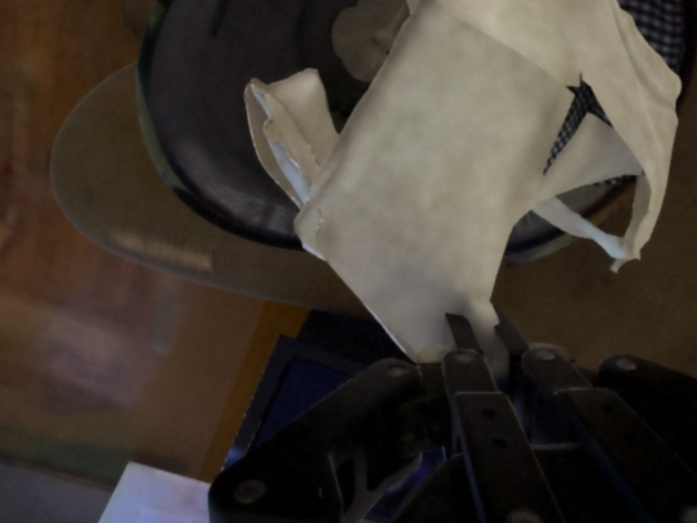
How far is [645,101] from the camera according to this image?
0.200 meters

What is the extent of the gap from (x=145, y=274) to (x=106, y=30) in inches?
30.76

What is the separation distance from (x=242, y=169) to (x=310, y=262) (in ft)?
0.711

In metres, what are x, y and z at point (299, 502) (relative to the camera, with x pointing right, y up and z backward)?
(-0.008, -0.042, -0.083)

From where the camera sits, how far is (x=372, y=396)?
10.8cm

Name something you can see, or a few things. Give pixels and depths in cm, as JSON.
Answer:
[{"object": "white cloth", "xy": [440, 107], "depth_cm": 15.2}]

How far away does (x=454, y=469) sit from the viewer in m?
0.088

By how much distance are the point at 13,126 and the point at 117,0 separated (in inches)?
20.04

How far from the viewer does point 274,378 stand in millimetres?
684

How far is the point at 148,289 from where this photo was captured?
5.463 feet

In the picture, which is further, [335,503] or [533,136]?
[533,136]

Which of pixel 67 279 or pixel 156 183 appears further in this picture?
pixel 67 279

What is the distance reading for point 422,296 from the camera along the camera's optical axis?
16.1 cm

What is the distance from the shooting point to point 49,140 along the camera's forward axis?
4.446 ft

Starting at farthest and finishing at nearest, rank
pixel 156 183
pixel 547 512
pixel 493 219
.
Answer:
pixel 156 183, pixel 493 219, pixel 547 512

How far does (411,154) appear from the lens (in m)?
0.153

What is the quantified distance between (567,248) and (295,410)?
46.0 centimetres

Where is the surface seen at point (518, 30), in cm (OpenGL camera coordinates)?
(6.0, 8.1, -15.3)
